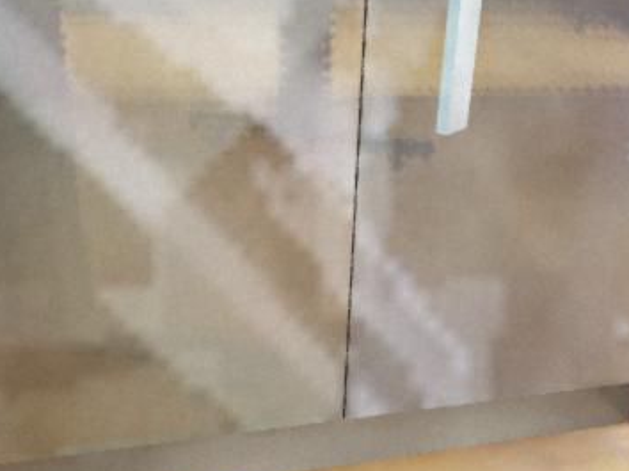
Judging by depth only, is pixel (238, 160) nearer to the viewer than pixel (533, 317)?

yep

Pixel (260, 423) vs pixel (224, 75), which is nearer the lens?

pixel (224, 75)

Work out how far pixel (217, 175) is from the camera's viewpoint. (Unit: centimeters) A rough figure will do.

57 cm

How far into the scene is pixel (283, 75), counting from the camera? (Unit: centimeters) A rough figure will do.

55 cm

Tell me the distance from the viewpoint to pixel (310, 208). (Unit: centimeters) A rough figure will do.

60 cm

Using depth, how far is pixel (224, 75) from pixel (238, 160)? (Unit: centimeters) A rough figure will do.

7 cm

